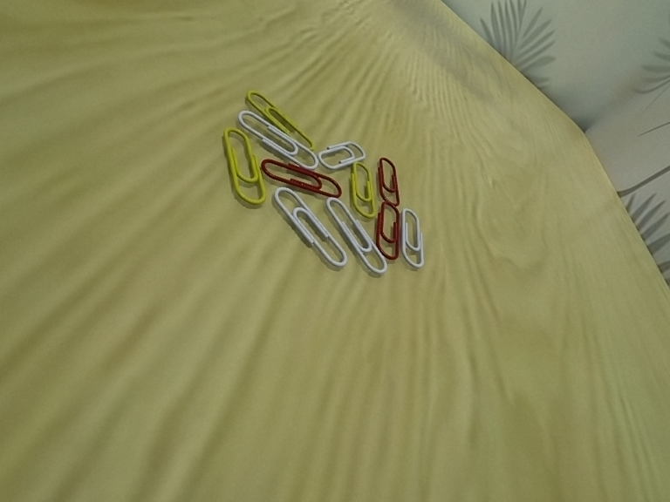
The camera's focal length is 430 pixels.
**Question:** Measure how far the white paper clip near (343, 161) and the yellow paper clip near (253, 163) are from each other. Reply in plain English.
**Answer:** The 3D distance between the white paper clip near (343, 161) and the yellow paper clip near (253, 163) comes to 40 millimeters.

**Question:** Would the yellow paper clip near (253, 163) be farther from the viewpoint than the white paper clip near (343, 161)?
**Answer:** no

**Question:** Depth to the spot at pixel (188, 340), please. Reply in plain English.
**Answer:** Relative to the camera, the spot at pixel (188, 340) sits at a depth of 80 millimeters.

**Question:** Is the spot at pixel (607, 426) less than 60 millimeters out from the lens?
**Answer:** no

